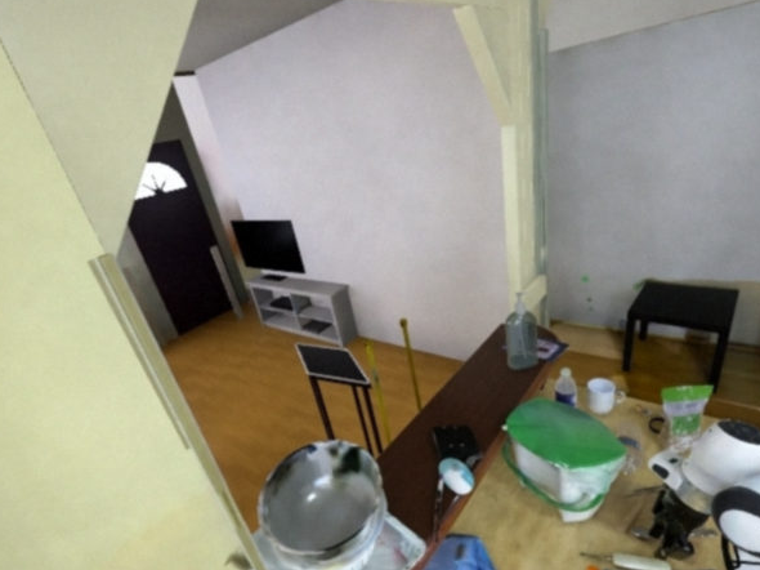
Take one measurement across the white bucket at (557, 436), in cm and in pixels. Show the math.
Real span ≈ 24.9 cm
Edges: (530, 489), (592, 416)
Span in the image = sqrt((592 - 530)^2 + (489 - 416)^2) = 96 px
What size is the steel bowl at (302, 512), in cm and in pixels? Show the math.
Real span ≈ 23.9 cm
Edges: (299, 559), (339, 439)
Span in the image = sqrt((339 - 299)^2 + (559 - 439)^2) = 126 px
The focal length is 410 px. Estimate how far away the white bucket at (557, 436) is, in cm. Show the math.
Distance = focal length * real span / span in the image = 410 * 24.9 / 96 = 106.3 cm
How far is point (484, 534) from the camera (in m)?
1.060
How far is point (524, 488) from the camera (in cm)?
116.1
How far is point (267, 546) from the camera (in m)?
0.928
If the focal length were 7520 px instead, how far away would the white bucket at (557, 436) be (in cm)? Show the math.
Distance = focal length * real span / span in the image = 7520 * 24.9 / 96 = 1950.5 cm
